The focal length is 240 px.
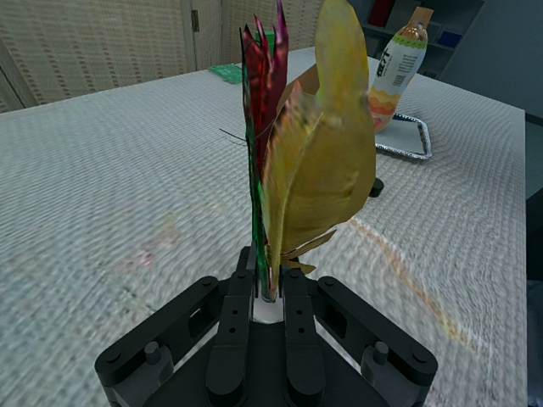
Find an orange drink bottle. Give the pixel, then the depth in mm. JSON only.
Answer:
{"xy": [396, 58], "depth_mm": 408}

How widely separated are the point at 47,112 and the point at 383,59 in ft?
1.96

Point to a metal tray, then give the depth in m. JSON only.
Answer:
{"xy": [422, 125], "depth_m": 0.543}

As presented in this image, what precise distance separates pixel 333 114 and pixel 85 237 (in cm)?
28.9

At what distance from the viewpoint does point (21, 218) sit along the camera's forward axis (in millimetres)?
264

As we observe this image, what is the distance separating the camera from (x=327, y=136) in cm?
10.1

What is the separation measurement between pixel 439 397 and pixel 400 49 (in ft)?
1.56

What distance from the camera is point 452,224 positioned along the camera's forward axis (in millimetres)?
352

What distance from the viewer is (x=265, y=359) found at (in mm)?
90

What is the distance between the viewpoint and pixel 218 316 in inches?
5.19

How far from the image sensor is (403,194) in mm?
384

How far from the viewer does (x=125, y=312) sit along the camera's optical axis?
0.21m

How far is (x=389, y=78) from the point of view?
16.97 inches

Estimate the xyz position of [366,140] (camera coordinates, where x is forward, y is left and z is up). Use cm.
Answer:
(9.9, -4.0, 2.6)

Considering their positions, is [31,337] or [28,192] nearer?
[31,337]

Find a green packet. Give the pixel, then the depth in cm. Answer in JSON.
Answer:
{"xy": [226, 70], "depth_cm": 63.5}

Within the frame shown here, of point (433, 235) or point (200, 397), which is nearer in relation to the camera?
point (200, 397)

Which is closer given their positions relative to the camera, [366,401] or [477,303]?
[366,401]

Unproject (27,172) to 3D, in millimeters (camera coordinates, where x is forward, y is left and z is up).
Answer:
(310, 319, 40)

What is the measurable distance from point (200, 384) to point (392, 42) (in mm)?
529
